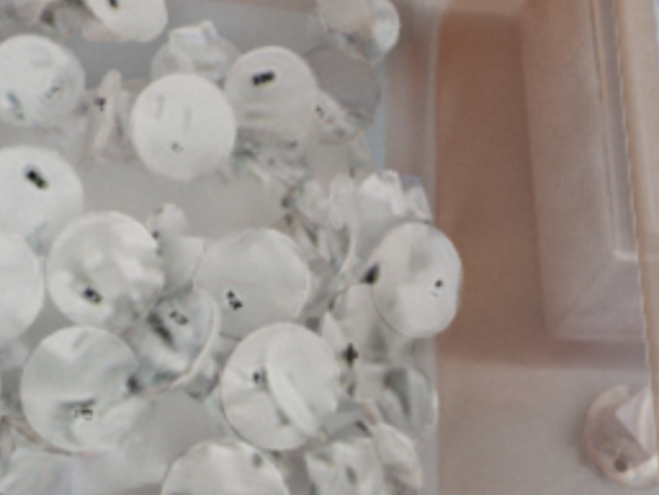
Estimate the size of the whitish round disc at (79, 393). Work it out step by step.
Real size ≈ 3.2 cm
Edge pixels: (79, 327), (79, 450)
Size in the image = 450 - 327 = 123 px
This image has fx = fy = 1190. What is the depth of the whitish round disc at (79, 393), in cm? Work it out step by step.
Distance = focal length × real size / size in the image = 1190 × 3.2 / 123 = 31.0 cm
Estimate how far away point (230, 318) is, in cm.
32.2
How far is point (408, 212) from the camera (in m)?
0.347
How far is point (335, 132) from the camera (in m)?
0.394
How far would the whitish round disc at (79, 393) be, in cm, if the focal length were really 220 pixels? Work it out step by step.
Distance = focal length × real size / size in the image = 220 × 3.2 / 123 = 5.7 cm
